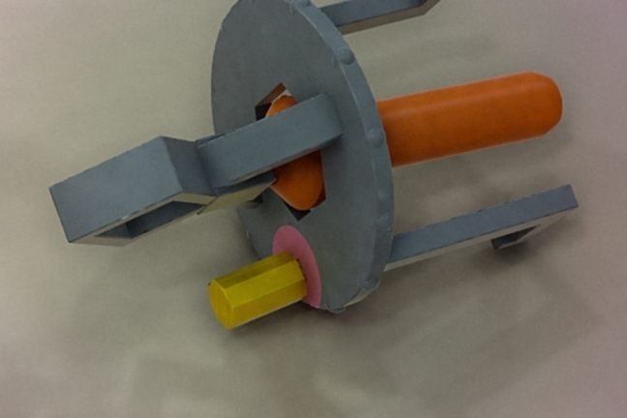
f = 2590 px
(1) Would a 0.91 inches slot accommodate the pin widthwise? (Y/N)
Solution: Y
